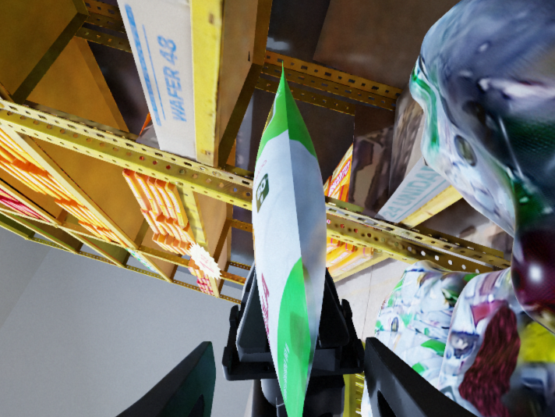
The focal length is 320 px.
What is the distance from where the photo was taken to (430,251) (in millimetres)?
559

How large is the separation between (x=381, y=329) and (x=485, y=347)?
8.98 inches

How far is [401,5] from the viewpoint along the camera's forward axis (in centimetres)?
51.1

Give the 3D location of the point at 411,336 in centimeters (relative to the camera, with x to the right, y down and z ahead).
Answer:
(17.5, 16.6, 40.9)

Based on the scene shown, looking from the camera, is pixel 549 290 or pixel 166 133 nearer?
pixel 549 290

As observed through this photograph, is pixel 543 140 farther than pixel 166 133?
No

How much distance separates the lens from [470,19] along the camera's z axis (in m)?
0.200

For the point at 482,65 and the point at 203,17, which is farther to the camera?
the point at 203,17

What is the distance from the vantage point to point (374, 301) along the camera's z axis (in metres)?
1.005

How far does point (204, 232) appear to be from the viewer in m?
0.859

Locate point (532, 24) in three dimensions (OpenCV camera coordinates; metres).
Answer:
(0.138, -0.099, 0.173)

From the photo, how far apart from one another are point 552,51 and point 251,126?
834 mm

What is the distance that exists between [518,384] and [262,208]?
10.02 inches

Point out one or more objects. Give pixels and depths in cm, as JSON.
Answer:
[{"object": "green white snack bag", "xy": [286, 271], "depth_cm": 10.0}, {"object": "yellow steel rack", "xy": [144, 149], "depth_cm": 54.3}]

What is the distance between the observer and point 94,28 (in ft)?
2.546

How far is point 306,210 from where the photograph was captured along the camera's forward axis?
0.387 feet

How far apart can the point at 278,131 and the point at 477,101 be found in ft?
0.407

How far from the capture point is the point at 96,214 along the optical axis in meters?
1.027
